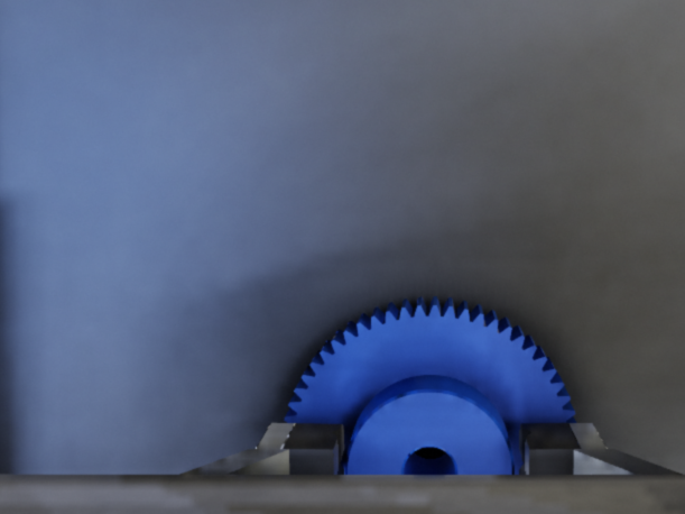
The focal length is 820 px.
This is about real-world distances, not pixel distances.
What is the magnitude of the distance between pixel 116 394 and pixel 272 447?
0.05 metres

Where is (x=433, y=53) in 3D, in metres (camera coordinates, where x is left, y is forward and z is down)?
(-0.019, 0.172, -0.043)

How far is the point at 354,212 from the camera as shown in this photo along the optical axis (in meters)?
0.18

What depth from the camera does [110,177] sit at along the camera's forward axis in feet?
0.60

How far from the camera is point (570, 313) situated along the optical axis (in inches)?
6.93

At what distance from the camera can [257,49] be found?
0.18m

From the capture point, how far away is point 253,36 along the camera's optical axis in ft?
0.58

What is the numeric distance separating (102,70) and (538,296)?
106 mm

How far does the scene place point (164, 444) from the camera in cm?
19.1

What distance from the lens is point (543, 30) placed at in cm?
16.8

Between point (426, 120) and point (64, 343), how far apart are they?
9.3 cm

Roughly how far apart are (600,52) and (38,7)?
0.395 feet

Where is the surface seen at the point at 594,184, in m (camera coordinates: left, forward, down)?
(-0.054, 0.171, -0.015)

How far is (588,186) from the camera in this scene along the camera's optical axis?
0.563 feet

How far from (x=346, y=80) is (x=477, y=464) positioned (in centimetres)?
8.3

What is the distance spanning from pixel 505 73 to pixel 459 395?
0.07 metres

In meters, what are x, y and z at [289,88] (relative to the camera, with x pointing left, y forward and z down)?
(0.011, 0.176, -0.036)

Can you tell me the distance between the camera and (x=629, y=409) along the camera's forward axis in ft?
0.58
